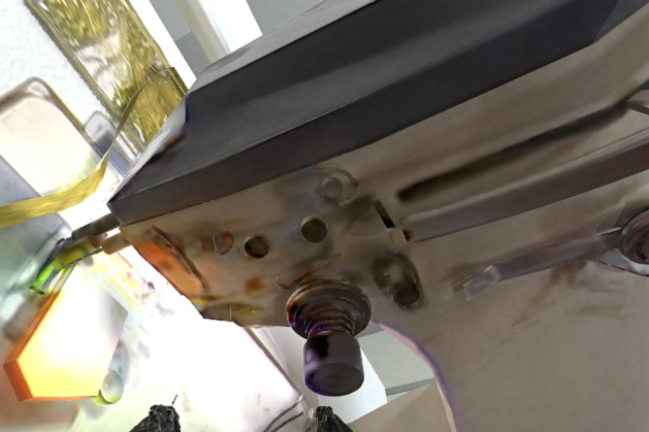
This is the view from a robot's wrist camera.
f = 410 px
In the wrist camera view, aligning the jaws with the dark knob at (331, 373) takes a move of 2.2cm right and 0.1cm up.
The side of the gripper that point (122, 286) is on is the left.
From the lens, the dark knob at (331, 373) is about 11.0cm away.
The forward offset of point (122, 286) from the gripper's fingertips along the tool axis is 12.8cm.
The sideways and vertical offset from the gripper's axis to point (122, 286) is 7.4cm left and 2.5cm down.
